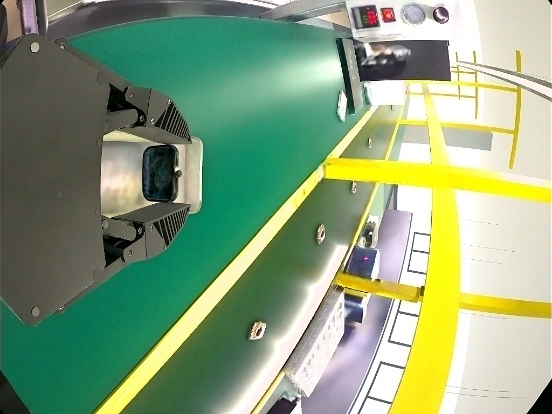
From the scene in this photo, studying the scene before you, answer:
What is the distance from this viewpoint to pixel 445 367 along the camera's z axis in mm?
376

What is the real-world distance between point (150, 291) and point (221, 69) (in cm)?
29.7

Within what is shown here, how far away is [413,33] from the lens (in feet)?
0.944

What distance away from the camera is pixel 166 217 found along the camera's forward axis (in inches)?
5.49

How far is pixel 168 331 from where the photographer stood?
25.1 centimetres

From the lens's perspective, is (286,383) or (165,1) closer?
(165,1)

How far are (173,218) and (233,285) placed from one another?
0.242 m

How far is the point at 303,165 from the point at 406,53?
582 millimetres

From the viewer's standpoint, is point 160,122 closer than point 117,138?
Yes

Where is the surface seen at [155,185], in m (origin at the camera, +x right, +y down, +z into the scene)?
(-0.102, -0.018, 0.181)

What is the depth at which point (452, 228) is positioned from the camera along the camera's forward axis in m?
0.742

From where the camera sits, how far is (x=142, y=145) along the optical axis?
20.7cm

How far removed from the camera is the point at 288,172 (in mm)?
446

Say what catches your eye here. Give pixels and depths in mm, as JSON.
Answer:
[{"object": "small white packet", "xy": [343, 103], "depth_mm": 638}]

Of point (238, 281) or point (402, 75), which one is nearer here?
point (238, 281)

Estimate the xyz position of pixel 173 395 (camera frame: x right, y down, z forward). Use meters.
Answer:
(-0.159, 0.294, 0.260)

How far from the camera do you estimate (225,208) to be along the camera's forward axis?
0.322 metres

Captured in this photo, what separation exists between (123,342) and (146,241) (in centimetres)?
19.0
